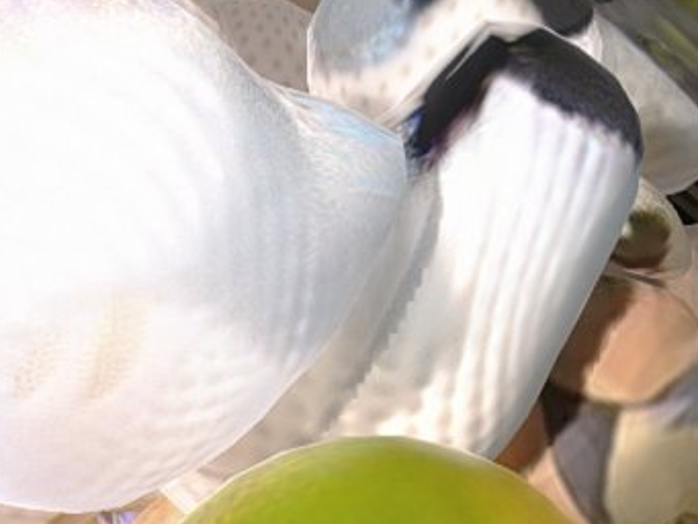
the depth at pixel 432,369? Around 24.3 centimeters.
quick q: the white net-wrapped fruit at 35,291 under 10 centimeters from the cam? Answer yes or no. no
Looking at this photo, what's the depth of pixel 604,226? Roughly 25.0 centimeters from the viewpoint.
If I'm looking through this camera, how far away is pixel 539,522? Close to 11.4 centimeters.
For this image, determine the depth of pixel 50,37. I'd estimate 18.4 centimeters.
